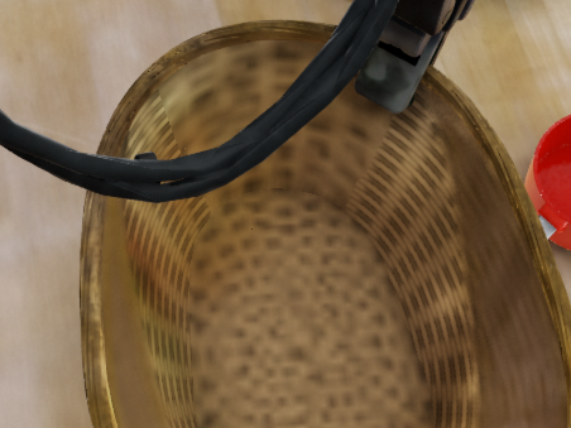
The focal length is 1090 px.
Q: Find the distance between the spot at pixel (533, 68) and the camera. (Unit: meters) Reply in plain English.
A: The spot at pixel (533, 68) is at a depth of 0.663 m.
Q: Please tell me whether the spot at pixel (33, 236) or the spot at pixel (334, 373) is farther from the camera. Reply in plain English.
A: Of the spot at pixel (33, 236) and the spot at pixel (334, 373), the more remote from the camera is the spot at pixel (33, 236).
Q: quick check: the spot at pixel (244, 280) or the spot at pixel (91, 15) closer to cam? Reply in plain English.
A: Out of the spot at pixel (244, 280) and the spot at pixel (91, 15), closest to the camera is the spot at pixel (244, 280).
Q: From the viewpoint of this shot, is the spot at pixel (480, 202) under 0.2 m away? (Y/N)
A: N
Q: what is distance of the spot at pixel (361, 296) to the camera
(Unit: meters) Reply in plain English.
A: The spot at pixel (361, 296) is at a depth of 0.433 m.
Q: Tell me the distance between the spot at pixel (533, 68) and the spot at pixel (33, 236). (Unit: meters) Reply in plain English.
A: The real-world distance between the spot at pixel (533, 68) and the spot at pixel (33, 236) is approximately 0.317 m.
